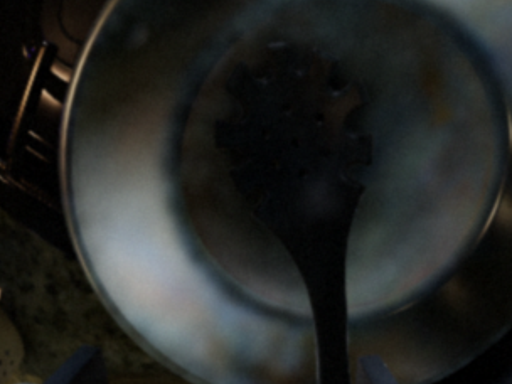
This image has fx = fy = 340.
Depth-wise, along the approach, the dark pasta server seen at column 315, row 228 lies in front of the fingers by 0.031 meters.
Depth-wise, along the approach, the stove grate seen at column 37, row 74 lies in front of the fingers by 0.049 meters.
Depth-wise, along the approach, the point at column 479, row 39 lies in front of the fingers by 0.036 meters.
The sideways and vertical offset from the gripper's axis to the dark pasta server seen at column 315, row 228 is 0.035 meters right and 0.047 meters up.
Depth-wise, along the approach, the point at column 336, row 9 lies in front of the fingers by 0.038 meters.
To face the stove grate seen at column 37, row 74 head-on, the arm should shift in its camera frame up.
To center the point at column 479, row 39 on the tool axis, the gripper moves 0.131 meters right and 0.142 meters up.
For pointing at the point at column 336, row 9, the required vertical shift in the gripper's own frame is up.
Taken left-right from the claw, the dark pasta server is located 0.035 meters right.
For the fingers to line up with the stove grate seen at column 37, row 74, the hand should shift 0.117 meters left.
